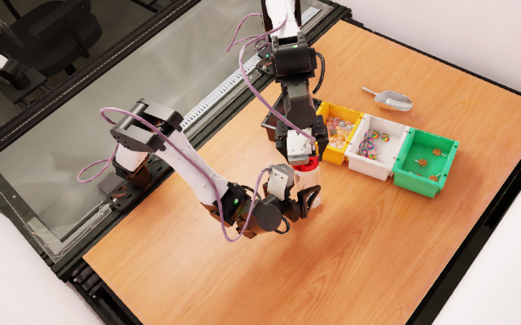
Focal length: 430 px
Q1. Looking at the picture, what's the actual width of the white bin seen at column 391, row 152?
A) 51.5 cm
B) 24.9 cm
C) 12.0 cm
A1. C) 12.0 cm

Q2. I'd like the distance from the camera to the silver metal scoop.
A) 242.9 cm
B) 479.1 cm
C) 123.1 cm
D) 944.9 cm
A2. C) 123.1 cm

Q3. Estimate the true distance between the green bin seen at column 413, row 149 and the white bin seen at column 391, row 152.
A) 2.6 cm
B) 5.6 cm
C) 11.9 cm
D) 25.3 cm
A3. B) 5.6 cm

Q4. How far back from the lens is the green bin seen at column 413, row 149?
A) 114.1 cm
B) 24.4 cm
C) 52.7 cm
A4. A) 114.1 cm

